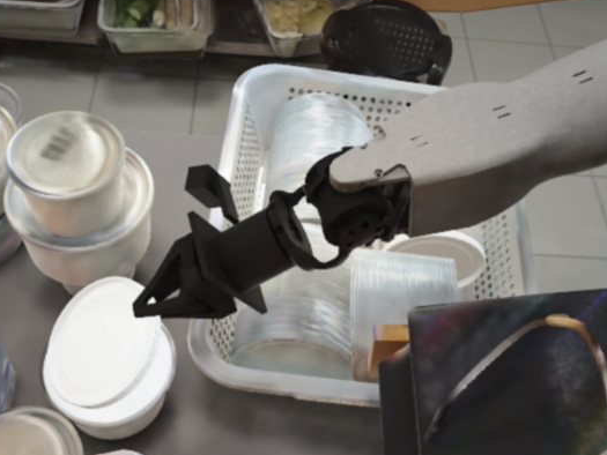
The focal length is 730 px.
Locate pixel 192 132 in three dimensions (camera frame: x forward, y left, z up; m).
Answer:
(2.148, 0.328, 0.282)

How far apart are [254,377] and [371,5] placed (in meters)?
1.475

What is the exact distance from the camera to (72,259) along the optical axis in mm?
724

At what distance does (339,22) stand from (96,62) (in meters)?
0.839

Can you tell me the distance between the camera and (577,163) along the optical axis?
0.618 metres

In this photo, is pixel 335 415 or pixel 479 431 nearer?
pixel 479 431

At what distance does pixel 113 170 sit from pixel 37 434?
0.827 ft

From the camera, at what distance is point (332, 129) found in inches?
33.83

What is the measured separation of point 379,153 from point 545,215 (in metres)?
1.641

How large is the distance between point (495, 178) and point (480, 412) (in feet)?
0.672

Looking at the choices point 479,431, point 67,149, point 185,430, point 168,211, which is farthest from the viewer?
point 168,211

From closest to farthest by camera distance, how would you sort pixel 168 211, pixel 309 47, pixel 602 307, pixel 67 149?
pixel 602 307, pixel 67 149, pixel 168 211, pixel 309 47

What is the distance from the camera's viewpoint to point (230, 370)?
691mm

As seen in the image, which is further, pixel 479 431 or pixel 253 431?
pixel 253 431

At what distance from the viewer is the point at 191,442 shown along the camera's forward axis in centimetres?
76.2

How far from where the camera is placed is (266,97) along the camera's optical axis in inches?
37.42

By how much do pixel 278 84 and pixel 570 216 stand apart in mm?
1423

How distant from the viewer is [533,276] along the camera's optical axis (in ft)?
2.578

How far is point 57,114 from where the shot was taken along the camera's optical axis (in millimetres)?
703

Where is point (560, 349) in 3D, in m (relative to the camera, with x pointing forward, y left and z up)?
(0.481, -0.169, -0.080)

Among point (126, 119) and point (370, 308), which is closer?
point (370, 308)

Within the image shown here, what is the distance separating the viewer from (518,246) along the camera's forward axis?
2.664 ft

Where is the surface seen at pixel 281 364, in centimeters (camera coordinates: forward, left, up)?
(74.9, 2.3, -14.0)
